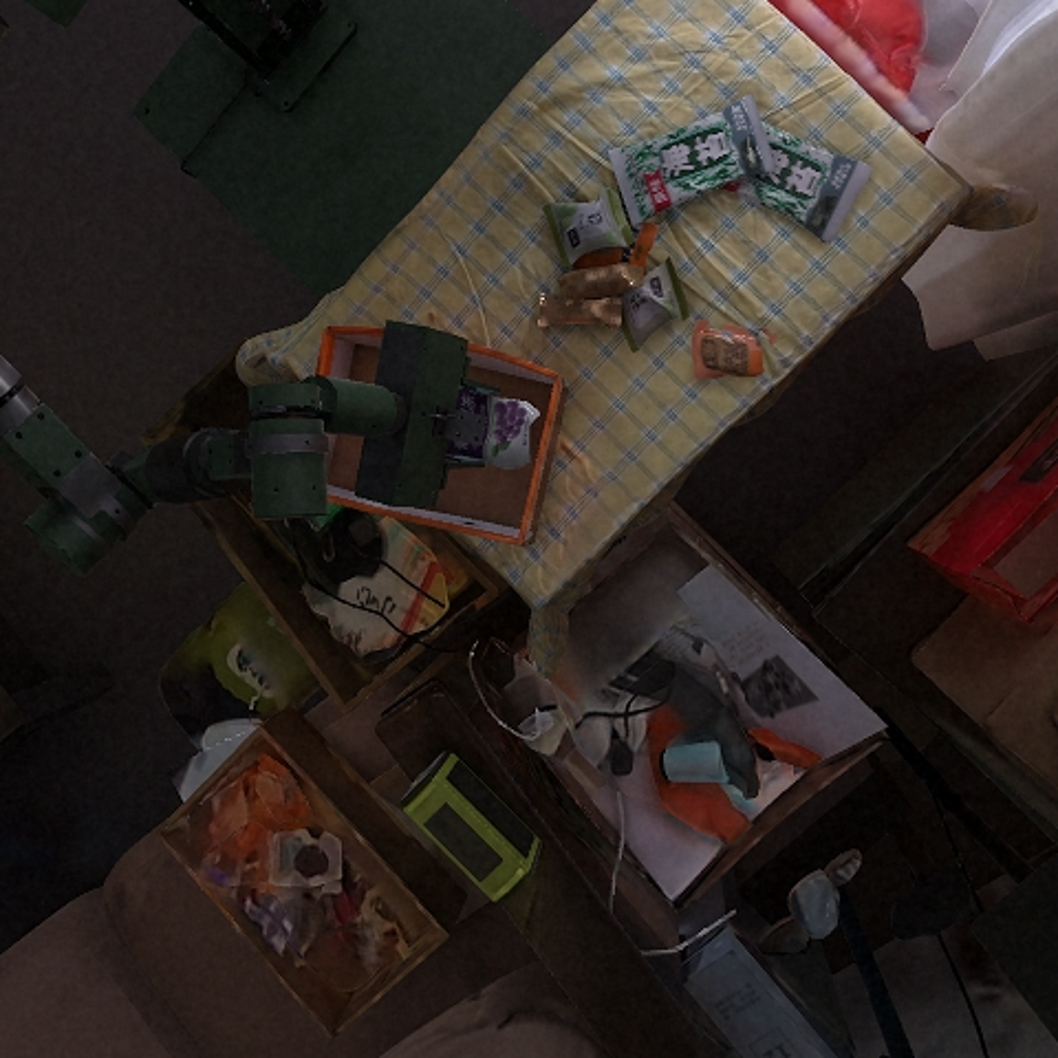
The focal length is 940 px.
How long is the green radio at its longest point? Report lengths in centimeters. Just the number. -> 16.0
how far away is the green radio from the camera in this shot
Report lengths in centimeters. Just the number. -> 100.6
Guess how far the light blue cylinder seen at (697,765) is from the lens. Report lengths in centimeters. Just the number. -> 114.9
